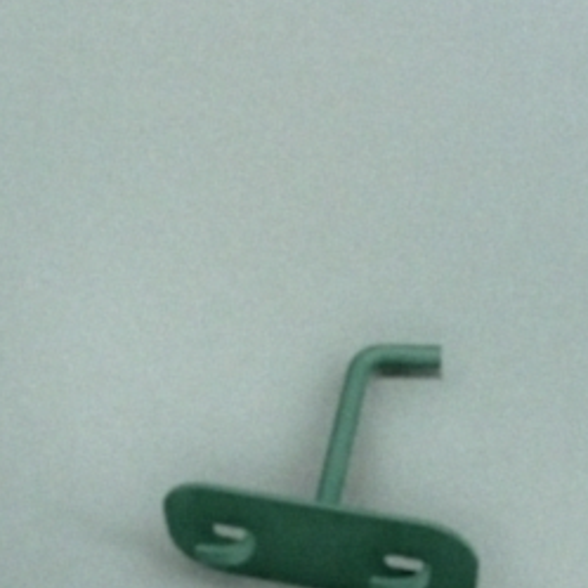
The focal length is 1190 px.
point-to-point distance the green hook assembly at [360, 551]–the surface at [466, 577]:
0.015 m
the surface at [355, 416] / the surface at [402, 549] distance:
0.027 m
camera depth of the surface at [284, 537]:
0.178 m
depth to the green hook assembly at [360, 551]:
0.176 m
